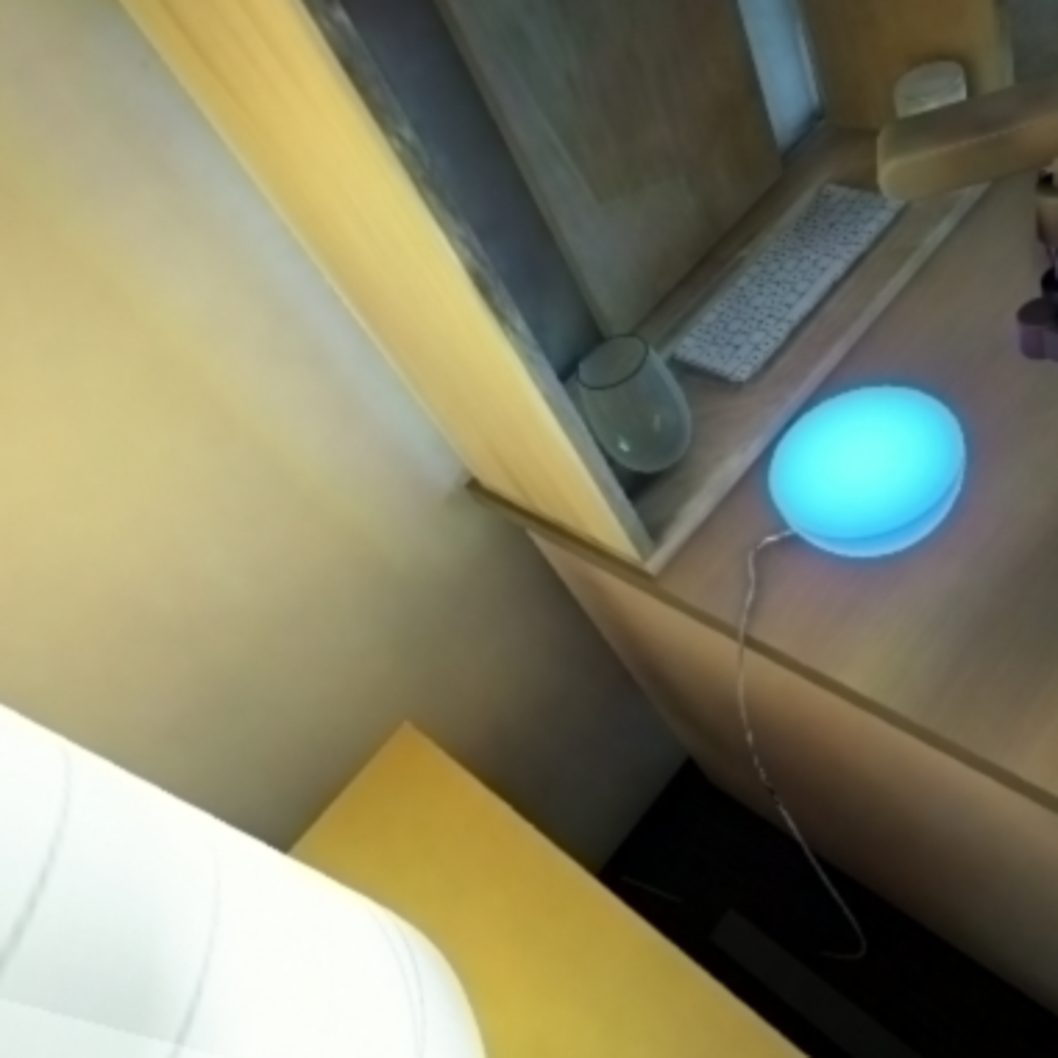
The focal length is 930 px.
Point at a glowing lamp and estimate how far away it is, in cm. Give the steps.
Location: (853, 463)
Endpoints: (802, 536), (938, 401)
Size in the image = sqrt((938 - 802)**2 + (536 - 401)**2) = 192 px
Physical size ~ 14.4 cm
Distance from the camera = focal length * physical size / size in the image = 930 * 14.4 / 192 = 69.8 cm
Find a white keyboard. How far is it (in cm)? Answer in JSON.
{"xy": [755, 316], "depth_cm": 91.3}
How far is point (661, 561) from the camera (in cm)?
78.9
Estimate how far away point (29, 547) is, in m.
0.693
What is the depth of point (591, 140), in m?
0.864
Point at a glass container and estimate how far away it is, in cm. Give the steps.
Location: (638, 388)
Endpoints: (602, 339), (665, 467)
Size in the image = sqrt((665 - 602)**2 + (467 - 339)**2) = 143 px
Physical size ~ 12.2 cm
Distance from the camera = focal length * physical size / size in the image = 930 * 12.2 / 143 = 79.3 cm
